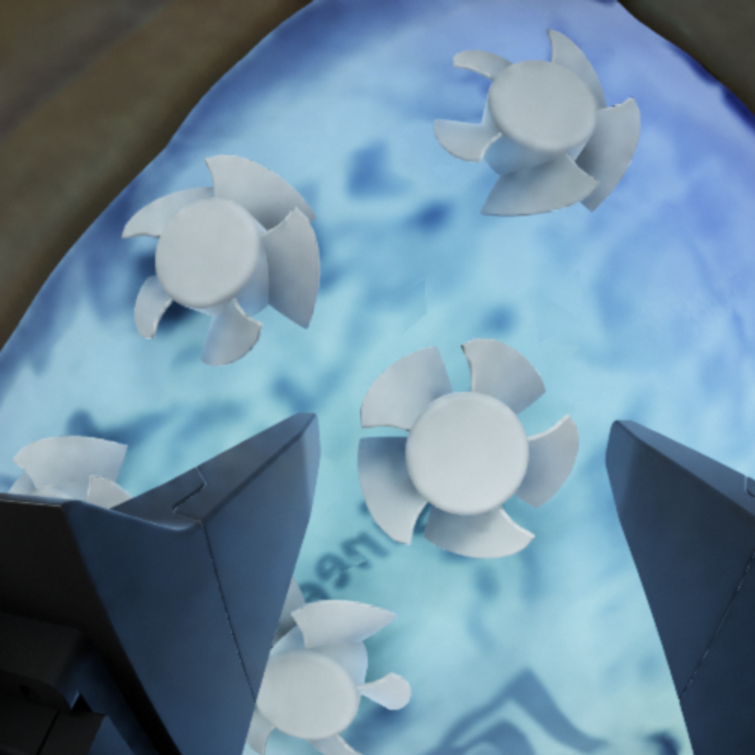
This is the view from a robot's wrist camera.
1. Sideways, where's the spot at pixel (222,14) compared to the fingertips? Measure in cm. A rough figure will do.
left 6cm
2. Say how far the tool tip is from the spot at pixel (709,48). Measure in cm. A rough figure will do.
around 16cm
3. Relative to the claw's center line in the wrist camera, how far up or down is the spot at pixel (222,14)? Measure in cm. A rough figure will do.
up 10cm
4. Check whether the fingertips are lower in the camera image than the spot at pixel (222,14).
yes
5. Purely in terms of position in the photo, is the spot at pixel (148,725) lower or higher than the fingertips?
lower
